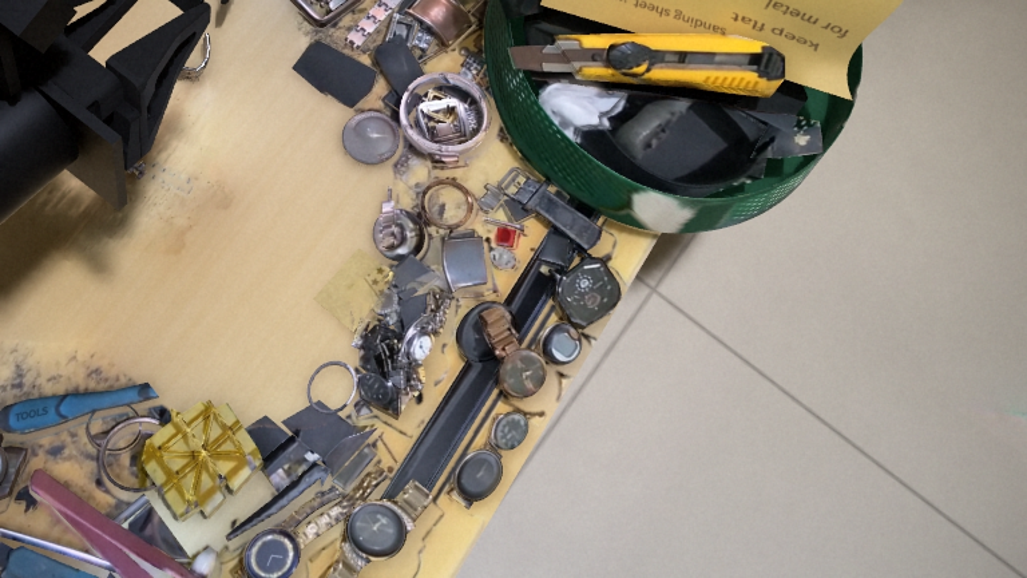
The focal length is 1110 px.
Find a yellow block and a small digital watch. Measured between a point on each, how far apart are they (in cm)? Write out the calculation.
Yellow block: at (197, 475), depth ≈ 66.4 cm
Small digital watch: at (556, 345), depth ≈ 74.8 cm
Difference across the image ≈ 23.1 cm
Depth difference = 74.8 − 66.4 = 8.4 cm
Distance = √(difference across the image² + depth difference²) = √(23.1² + 8.4²) = 24.6 cm
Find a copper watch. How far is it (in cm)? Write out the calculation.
Pixel: (523, 361)
Edges: (502, 309), (529, 397)
Apparent size = √((529 − 502)² + (397 − 309)²) = 92 px
Actual size ≈ 6.3 cm
Depth = focal length × actual size ÷ apparent size = 1110 × 6.3 ÷ 92 = 76.0 cm
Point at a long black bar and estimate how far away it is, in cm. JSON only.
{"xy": [472, 392], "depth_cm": 73.6}
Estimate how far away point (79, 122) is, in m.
0.492
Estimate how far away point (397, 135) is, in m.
0.772
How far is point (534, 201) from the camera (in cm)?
77.7
